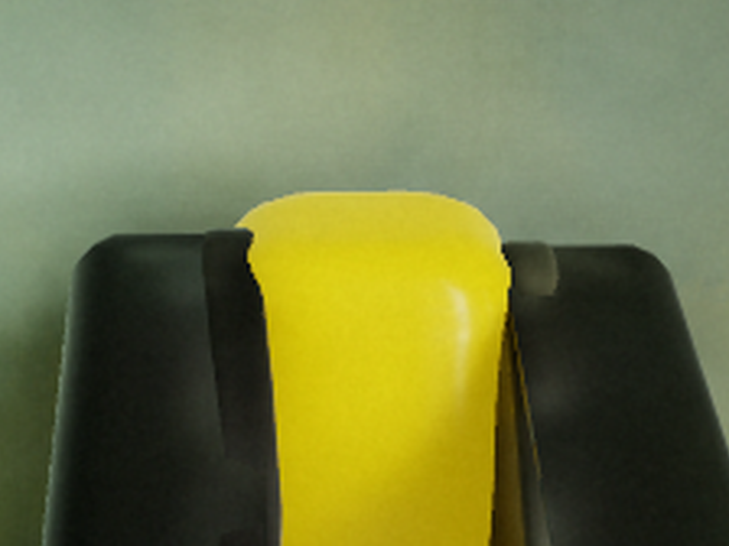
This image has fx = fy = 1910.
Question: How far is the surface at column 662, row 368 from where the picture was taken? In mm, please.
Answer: 65

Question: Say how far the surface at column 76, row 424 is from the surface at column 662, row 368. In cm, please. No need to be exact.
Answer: 2

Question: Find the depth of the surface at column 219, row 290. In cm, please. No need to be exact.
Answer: 7

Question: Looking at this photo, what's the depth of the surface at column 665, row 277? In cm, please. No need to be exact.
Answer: 7

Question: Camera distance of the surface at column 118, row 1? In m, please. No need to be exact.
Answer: 0.08

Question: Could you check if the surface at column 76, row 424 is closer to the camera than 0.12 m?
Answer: yep

